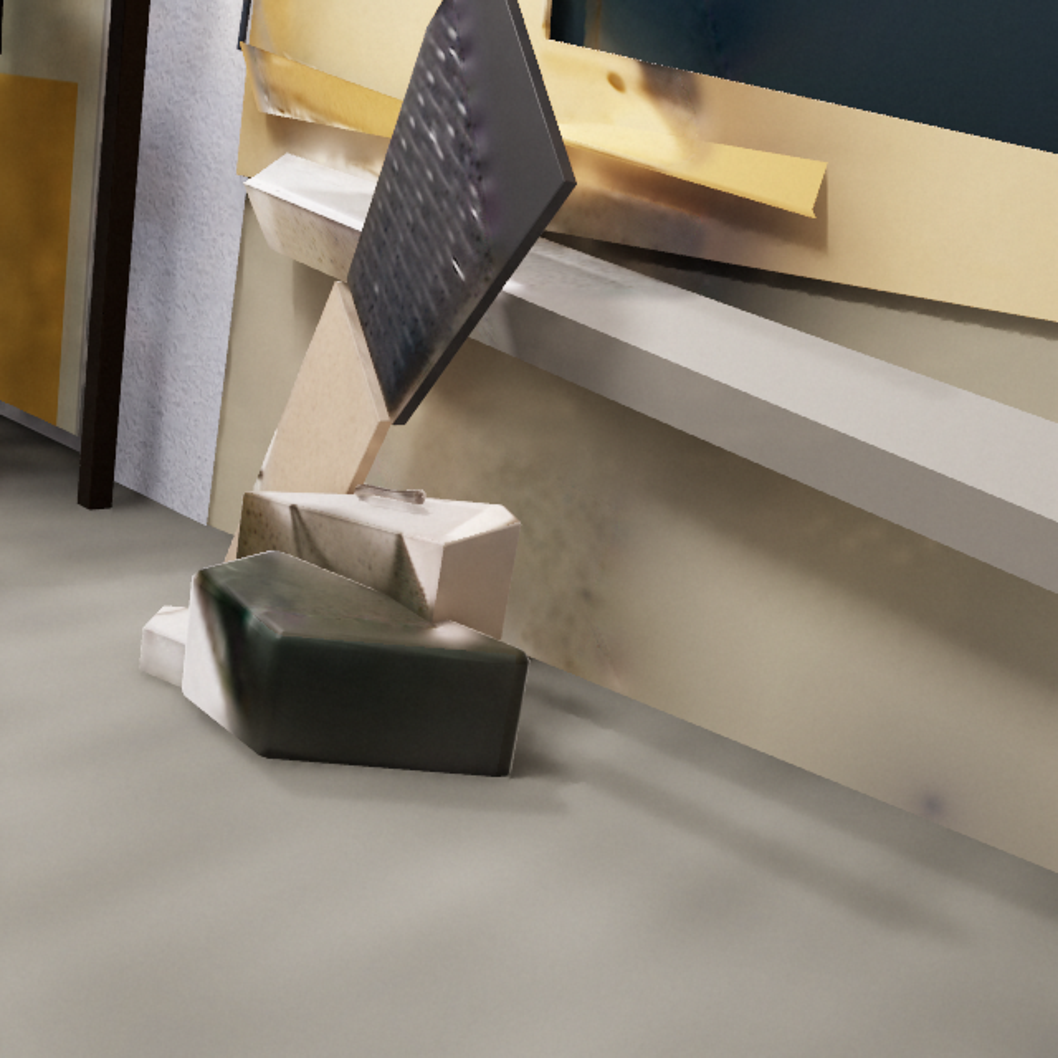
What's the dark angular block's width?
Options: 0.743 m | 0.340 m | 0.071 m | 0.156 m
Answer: 0.156 m
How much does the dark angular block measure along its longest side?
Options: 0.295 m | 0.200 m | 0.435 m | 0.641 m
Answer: 0.295 m
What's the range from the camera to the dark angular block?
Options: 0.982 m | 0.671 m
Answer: 0.982 m
